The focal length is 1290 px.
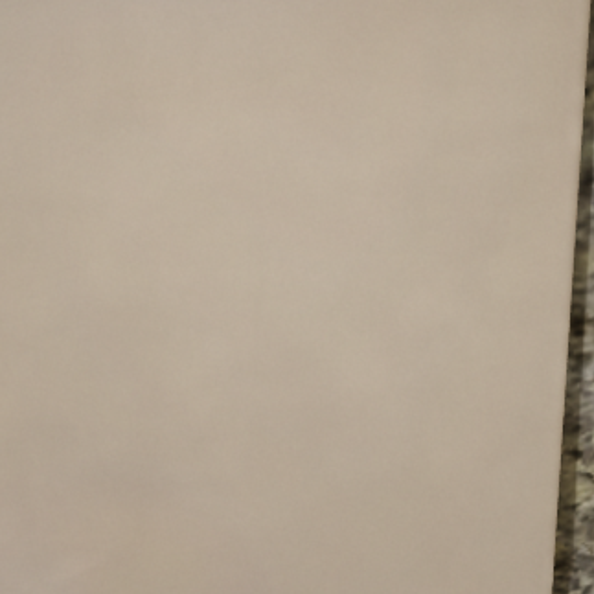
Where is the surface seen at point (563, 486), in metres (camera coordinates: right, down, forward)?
(0.113, 0.080, 0.549)

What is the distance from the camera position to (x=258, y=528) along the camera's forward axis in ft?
1.542

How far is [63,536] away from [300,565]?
0.284 ft

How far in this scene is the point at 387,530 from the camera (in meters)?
0.473

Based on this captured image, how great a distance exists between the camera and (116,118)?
1.273 feet

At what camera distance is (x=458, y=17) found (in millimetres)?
376

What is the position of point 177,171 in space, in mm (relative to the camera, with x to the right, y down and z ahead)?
(-37, -39, 398)

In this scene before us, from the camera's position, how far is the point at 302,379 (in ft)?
1.438

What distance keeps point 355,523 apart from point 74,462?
0.103 meters

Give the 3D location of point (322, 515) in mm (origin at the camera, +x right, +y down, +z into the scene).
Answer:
(9, 78, 468)

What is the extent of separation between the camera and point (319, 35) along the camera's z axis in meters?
0.377

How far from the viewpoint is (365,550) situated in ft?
1.566

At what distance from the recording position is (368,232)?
1.349ft

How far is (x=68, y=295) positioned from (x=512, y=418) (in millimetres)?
157

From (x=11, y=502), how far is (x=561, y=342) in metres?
0.199

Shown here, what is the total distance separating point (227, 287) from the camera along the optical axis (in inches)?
16.50

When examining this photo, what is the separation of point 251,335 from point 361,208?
5.8 cm
